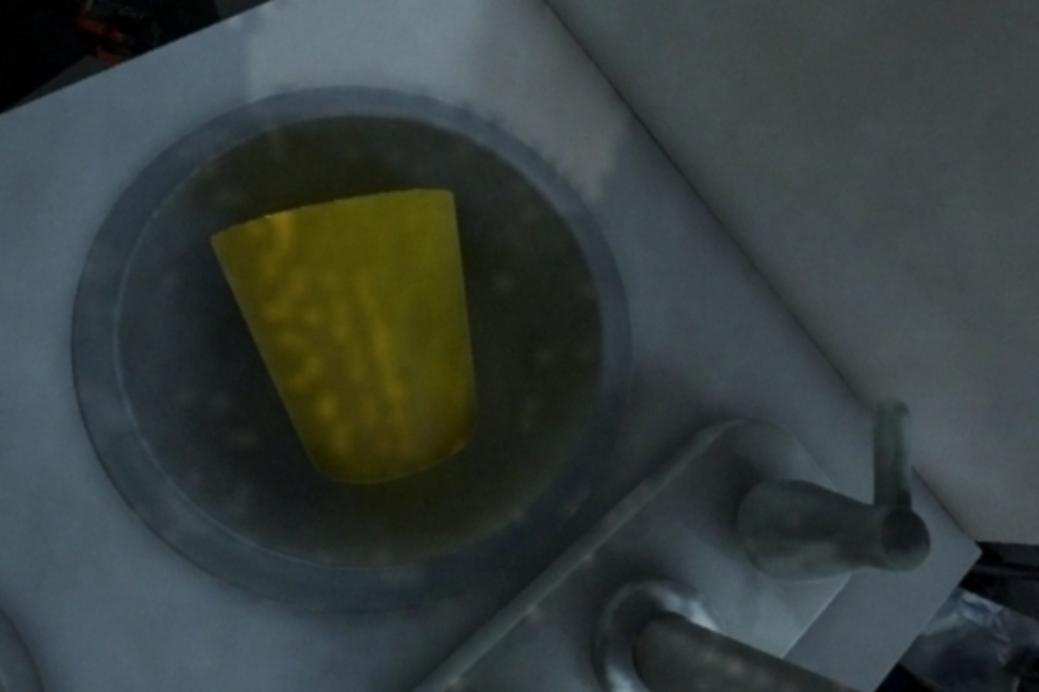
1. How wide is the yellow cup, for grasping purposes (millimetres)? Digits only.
64
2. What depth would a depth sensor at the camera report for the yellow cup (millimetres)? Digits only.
157
